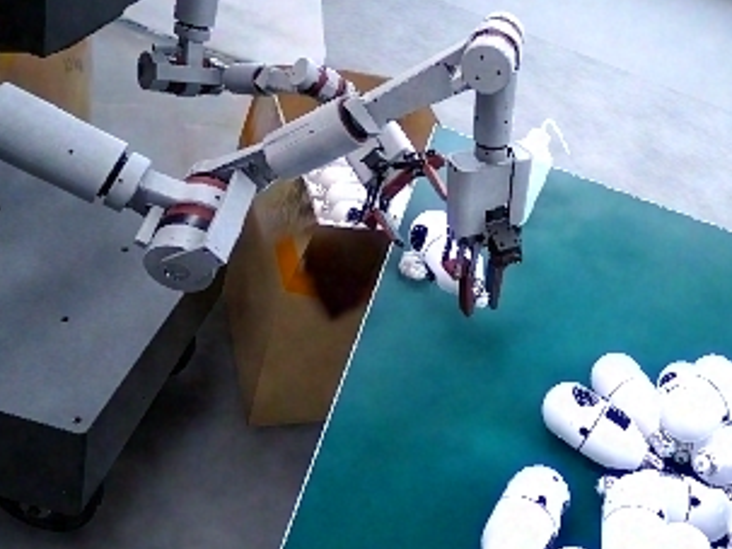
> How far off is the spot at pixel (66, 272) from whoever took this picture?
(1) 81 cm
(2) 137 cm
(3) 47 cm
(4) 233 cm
(2)
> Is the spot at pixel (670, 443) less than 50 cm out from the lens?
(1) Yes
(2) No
(2)
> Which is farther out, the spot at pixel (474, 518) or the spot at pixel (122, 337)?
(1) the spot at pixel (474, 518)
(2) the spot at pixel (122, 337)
(2)
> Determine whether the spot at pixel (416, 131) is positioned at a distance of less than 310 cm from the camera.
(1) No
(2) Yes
(2)
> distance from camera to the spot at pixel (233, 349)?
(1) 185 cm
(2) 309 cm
(1)
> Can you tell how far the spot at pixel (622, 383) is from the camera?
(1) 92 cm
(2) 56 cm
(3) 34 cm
(1)
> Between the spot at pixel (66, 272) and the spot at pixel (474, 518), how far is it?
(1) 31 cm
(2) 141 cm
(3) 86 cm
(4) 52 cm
(3)
